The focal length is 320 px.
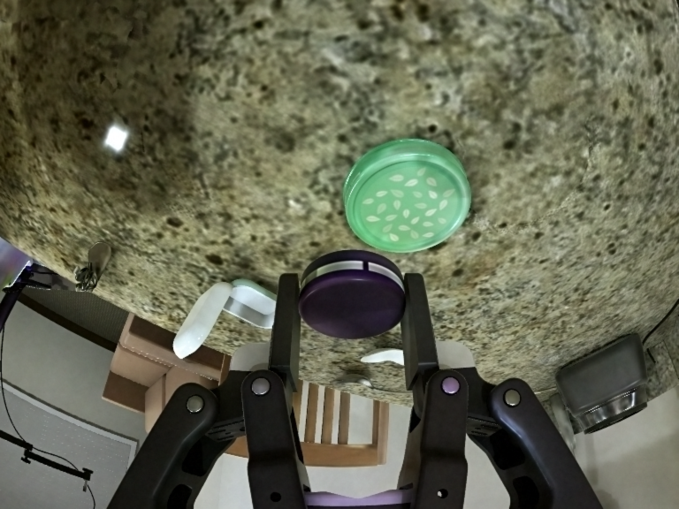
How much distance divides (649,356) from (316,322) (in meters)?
0.740

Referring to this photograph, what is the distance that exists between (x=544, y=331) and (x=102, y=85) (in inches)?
17.47

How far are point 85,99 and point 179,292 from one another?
173 millimetres

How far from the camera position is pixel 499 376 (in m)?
0.409

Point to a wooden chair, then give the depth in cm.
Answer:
(332, 456), 73.0 cm

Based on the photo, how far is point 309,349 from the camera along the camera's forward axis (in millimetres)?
322

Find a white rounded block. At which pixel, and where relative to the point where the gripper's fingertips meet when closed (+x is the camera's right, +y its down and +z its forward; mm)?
[233,294], offset (-89, 20, 125)

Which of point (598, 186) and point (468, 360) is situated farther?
point (598, 186)

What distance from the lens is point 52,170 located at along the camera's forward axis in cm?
15.2

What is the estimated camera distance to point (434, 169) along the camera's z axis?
146 mm

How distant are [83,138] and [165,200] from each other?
68mm

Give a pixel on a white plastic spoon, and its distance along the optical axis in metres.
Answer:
[399,358], 0.326 metres

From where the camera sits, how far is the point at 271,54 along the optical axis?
119mm

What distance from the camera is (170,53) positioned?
0.114 meters

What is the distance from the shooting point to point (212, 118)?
14.1 cm

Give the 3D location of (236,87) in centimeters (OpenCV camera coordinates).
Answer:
(-4.8, -7.7, 13.0)

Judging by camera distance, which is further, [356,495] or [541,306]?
[356,495]

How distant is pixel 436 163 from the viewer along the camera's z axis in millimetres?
143

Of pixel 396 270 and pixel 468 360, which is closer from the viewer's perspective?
pixel 468 360

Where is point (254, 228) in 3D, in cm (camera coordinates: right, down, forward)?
(-5.4, -1.6, 19.7)
